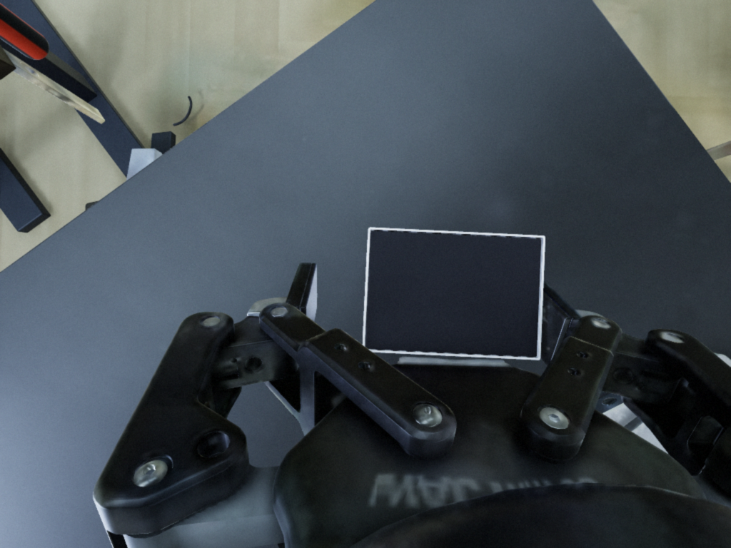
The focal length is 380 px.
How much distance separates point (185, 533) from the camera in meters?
0.067

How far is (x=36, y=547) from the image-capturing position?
281mm

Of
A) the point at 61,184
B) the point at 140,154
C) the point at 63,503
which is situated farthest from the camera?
the point at 61,184

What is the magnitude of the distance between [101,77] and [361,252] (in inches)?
44.87

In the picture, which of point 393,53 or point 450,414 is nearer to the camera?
point 450,414

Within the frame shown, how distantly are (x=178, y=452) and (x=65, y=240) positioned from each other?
0.973 feet

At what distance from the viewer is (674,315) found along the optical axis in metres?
0.295

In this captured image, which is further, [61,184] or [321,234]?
[61,184]

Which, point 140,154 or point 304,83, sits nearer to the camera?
point 304,83

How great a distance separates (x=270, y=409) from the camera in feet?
0.941

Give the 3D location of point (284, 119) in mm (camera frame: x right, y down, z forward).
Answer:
(-62, -119, 291)

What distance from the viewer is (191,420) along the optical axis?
75 millimetres

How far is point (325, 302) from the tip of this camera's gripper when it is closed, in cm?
12.8

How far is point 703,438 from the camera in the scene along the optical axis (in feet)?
0.326

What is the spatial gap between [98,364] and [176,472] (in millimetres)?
279

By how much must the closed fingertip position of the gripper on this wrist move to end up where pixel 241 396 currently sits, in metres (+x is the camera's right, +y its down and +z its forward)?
(-0.115, 0.092, 0.113)

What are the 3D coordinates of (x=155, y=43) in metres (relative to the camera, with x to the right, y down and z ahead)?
(-0.570, -0.626, 1.025)

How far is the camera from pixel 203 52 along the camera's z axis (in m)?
1.028

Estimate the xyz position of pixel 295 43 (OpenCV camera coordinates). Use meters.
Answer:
(-0.192, -0.632, 1.034)

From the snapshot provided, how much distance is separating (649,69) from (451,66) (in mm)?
1128

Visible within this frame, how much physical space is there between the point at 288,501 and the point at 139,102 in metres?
1.234

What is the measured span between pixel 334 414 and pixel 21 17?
4.761ft

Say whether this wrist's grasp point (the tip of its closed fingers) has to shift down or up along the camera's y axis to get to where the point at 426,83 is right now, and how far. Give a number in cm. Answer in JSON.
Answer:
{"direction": "up", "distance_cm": 14.9}

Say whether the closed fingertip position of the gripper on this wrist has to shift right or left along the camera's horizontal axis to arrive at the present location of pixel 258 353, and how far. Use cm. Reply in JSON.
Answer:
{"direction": "left", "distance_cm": 5.3}

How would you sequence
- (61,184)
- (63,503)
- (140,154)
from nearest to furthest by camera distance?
(63,503) < (140,154) < (61,184)

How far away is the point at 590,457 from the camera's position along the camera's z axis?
0.075 metres

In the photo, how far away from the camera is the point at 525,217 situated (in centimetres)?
29.4
